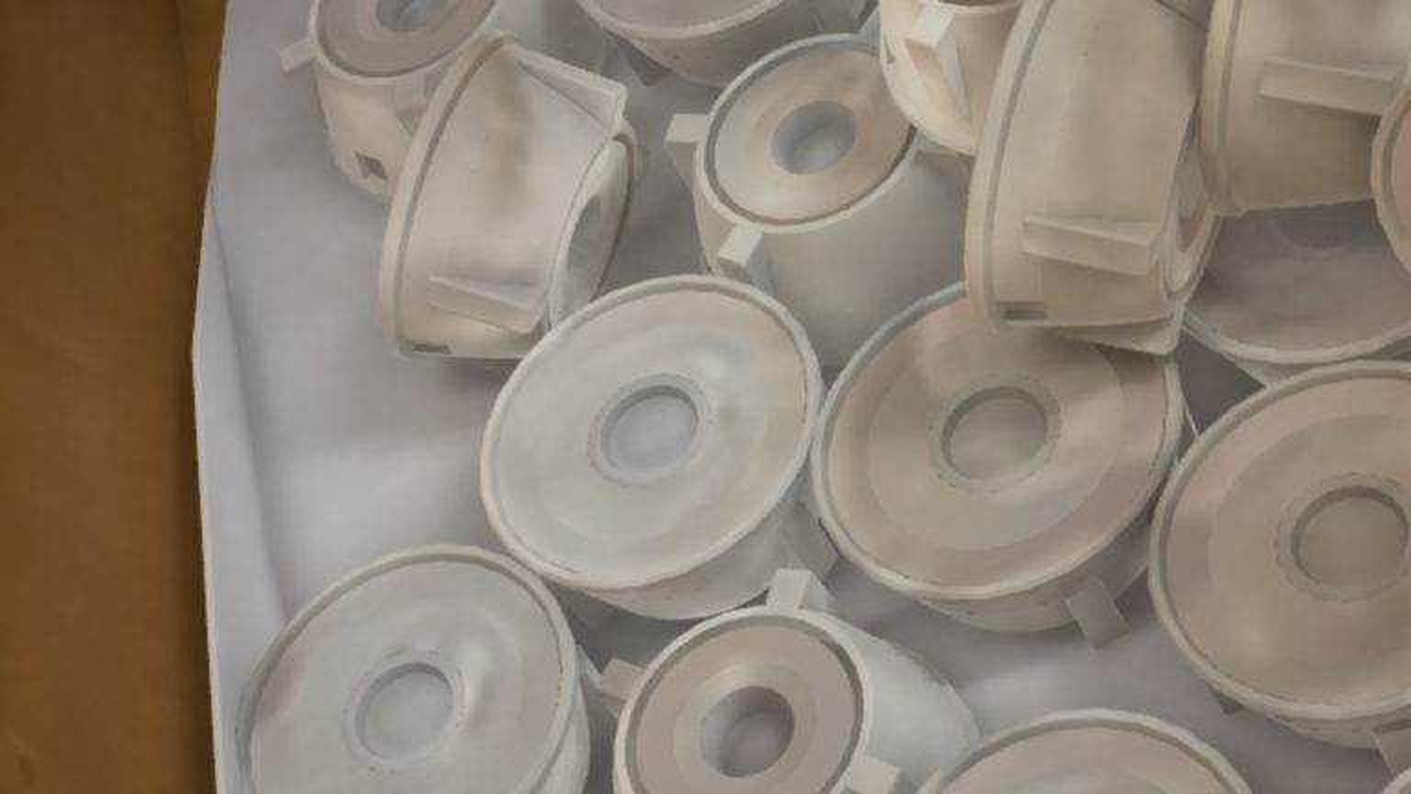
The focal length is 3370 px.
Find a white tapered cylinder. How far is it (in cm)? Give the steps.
Pixel: (515, 258)
Edge pixels: (458, 356), (563, 62)
Span in the image = √((563 - 458)² + (356 - 62)²) = 312 px
Real span ≈ 3.5 cm
Distance from the camera = focal length × real span / span in the image = 3370 × 3.5 / 312 = 37.8 cm
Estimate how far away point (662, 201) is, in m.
0.394
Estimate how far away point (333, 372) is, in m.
0.399
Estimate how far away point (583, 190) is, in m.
0.369
